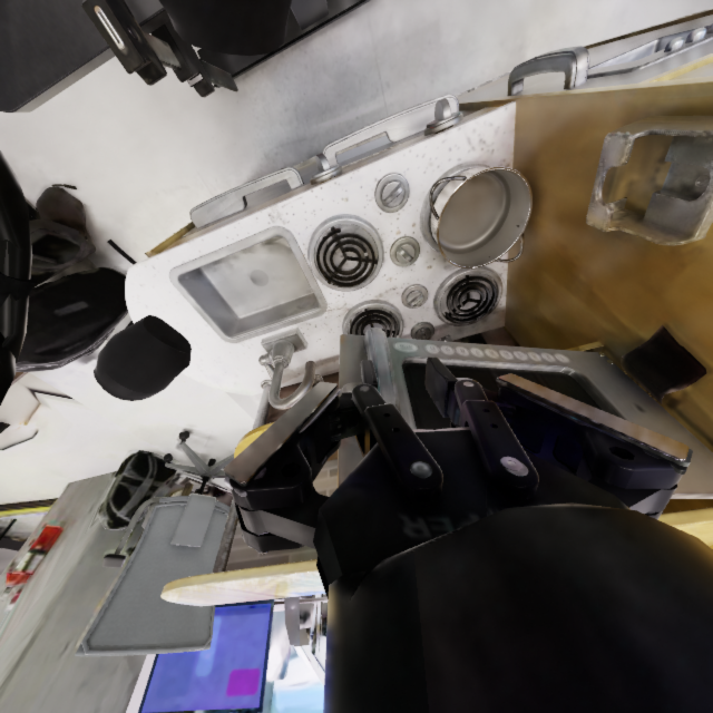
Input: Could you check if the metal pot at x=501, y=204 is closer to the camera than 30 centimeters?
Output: No
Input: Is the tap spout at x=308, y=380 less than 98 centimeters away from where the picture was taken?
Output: Yes
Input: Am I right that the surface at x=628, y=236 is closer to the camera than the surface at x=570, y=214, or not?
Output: Yes
